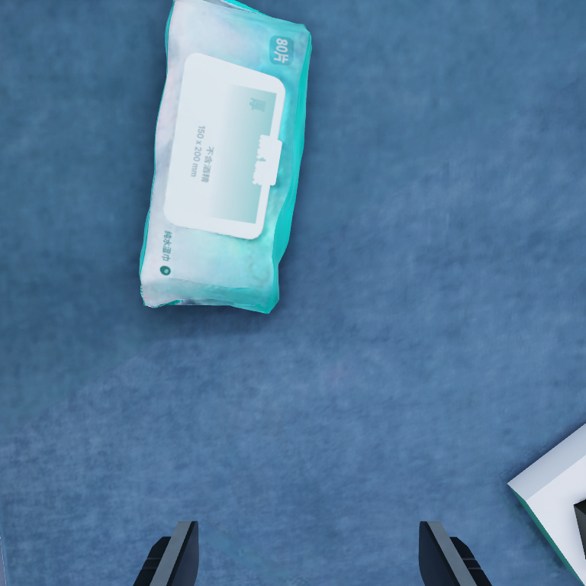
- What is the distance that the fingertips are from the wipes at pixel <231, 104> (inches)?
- about 9.3 in
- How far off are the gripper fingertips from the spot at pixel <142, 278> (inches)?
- about 7.0 in
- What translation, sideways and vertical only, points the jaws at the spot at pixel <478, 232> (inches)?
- 5.8 in right; 5.3 in up
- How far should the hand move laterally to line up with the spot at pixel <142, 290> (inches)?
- 4.2 in left
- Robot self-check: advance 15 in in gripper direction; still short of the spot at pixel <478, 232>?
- nope
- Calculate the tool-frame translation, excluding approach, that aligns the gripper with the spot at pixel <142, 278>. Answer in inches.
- 4.1 in left; 3.9 in up
